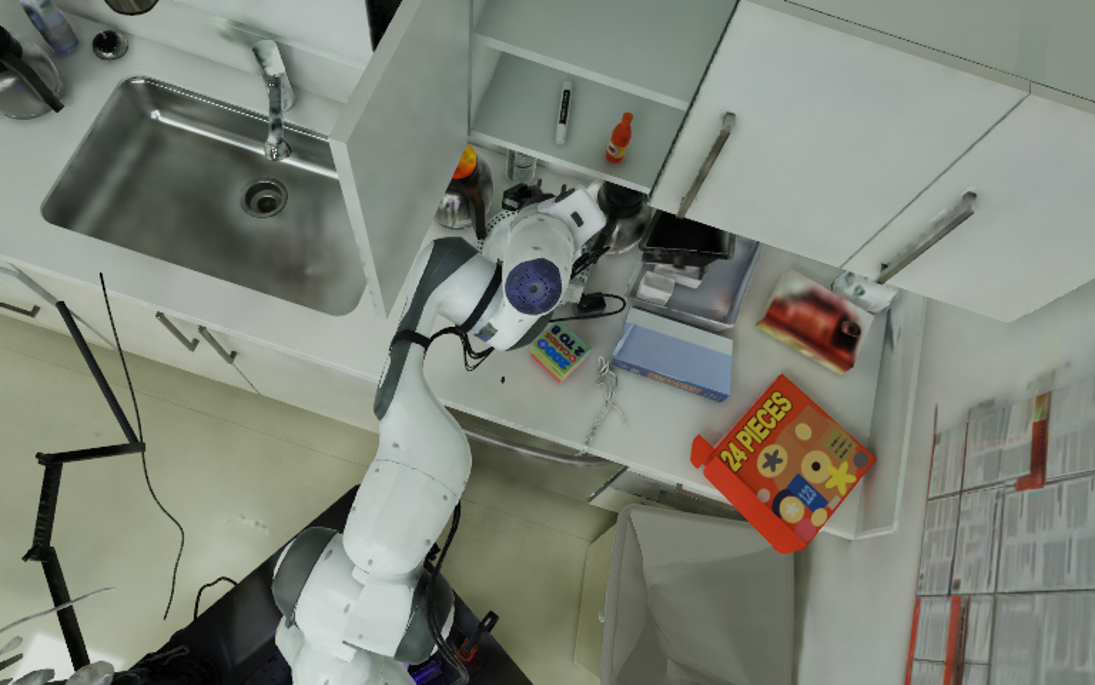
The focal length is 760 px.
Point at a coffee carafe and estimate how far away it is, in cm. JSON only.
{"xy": [464, 201], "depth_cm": 164.2}
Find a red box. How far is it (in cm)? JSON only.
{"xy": [762, 460], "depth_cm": 158.5}
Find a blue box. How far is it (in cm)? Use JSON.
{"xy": [640, 348], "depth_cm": 163.6}
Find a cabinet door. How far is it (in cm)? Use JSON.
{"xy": [803, 90], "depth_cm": 94.8}
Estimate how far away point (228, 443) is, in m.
2.368
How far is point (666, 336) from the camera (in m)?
1.649
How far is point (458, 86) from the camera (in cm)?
108.2
